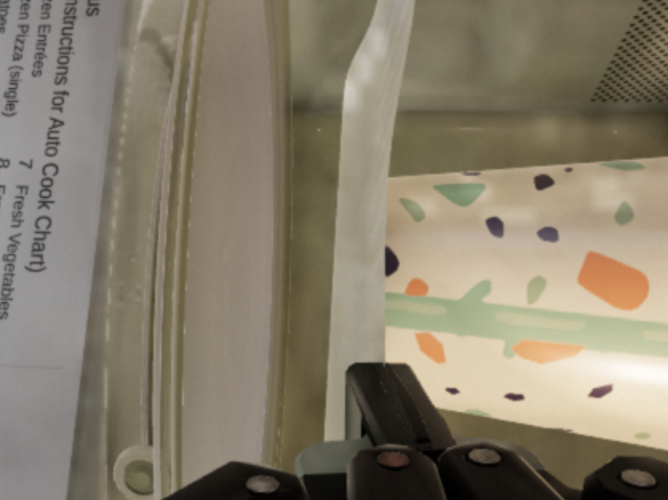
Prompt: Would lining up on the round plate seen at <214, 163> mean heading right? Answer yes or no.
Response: No.

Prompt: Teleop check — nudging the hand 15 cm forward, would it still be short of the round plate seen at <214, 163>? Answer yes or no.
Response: No.

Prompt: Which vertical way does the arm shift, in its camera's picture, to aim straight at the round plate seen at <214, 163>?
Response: Up.

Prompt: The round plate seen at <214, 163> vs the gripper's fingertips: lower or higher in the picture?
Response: Higher.

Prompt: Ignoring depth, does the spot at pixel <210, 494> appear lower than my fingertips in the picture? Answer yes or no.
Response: Yes.

